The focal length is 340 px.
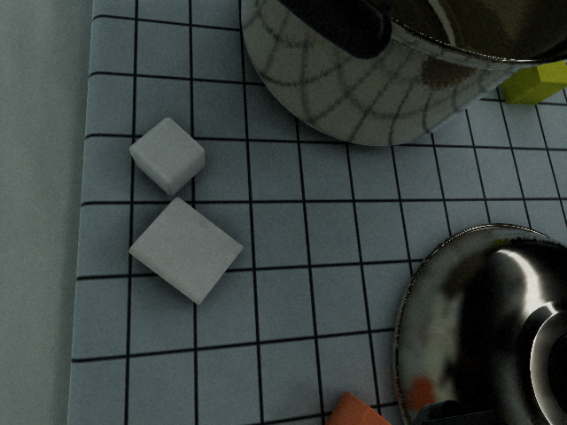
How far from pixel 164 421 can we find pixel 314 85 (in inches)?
8.51

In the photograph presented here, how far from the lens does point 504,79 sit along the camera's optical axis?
19.5 cm

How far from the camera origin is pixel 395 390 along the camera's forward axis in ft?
0.748

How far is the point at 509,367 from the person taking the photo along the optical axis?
20.6 cm

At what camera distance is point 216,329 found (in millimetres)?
213

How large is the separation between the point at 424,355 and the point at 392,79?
16.8 centimetres

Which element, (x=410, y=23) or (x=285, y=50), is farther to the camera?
(x=410, y=23)

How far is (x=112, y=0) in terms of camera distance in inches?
9.84

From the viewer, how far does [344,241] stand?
24.5cm

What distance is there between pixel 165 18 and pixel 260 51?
8.7 centimetres

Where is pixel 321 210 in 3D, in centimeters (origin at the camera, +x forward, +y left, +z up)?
(24.7, -2.7, 0.2)

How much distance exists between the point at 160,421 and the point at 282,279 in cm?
10.7

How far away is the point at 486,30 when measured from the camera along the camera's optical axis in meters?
0.278

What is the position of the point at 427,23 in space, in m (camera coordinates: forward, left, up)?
(0.311, -0.131, 0.171)

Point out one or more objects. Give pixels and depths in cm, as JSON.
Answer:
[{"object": "white block", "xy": [182, 229], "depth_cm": 19.6}, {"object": "white cube", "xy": [165, 158], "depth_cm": 20.3}]

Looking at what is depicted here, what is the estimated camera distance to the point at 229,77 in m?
0.256

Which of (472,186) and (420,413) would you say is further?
(472,186)

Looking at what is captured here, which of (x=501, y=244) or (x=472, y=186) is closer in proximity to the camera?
(x=501, y=244)
